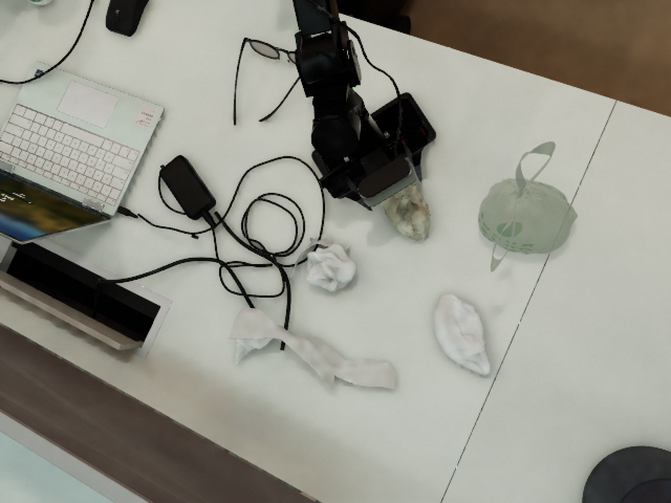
Which is farther from the spot the photo was taken from, the tissue at column 464, row 340 or the black power adapter at column 176, row 181?
Answer: the black power adapter
What's the camera-distance offset of the silver laptop at column 44, row 127 beyond the crumpled white tissues at column 251, row 325? Give it in millimetres.
Answer: about 230 mm
How far off is the point at column 63, row 70 from whoever took this picture? Give it in millimetres.
Answer: about 1326 mm
